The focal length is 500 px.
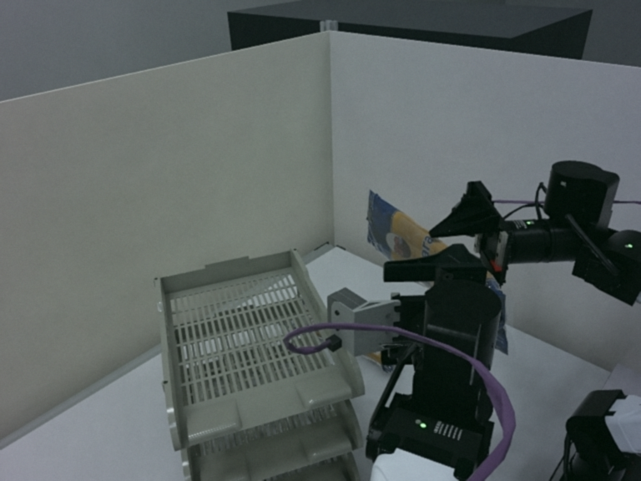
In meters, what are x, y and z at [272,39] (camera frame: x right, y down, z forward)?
(-0.139, -0.580, 1.432)

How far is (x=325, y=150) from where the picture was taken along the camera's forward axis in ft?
4.14

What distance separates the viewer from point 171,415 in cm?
58.1

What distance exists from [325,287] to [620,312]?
0.61 meters

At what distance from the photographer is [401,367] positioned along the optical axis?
0.41 metres

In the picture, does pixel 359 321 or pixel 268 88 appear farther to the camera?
pixel 268 88

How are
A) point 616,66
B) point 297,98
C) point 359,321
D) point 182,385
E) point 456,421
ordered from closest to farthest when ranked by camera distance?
point 456,421, point 359,321, point 182,385, point 616,66, point 297,98

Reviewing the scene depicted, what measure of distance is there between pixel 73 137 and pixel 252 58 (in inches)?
15.22

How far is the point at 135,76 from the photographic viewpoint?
32.89 inches

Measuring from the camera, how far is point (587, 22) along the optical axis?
4.239 feet

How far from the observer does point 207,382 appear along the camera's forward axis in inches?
37.54

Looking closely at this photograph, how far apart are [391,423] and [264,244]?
873 millimetres

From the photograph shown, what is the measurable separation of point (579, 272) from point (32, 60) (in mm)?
1826

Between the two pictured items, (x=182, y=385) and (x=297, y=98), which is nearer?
(x=182, y=385)

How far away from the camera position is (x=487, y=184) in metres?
1.00

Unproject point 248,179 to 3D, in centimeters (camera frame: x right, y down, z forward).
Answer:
(-16.0, -13.6, 110.1)

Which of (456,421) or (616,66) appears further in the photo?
(616,66)

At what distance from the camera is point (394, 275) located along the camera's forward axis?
0.50 meters

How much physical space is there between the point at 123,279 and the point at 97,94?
0.35m

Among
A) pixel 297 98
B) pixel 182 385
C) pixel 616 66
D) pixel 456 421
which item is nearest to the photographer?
pixel 456 421

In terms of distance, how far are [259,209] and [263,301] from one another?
217mm

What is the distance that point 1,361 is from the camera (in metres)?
0.83

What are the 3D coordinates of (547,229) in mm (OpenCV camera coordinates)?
(286, -14, 624)
